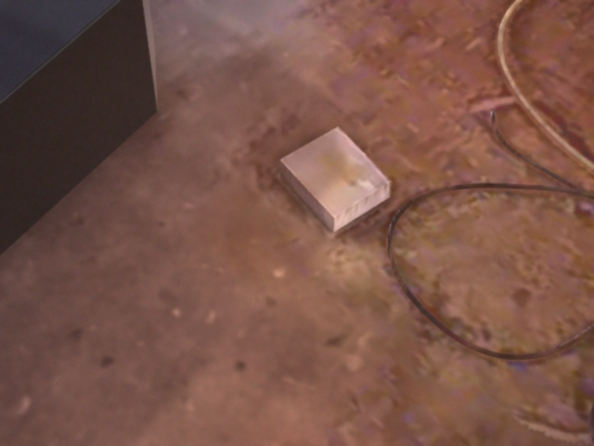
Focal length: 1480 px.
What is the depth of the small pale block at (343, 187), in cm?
154.6
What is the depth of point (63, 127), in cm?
142.4
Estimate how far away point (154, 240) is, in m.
1.515
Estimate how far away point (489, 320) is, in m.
1.469
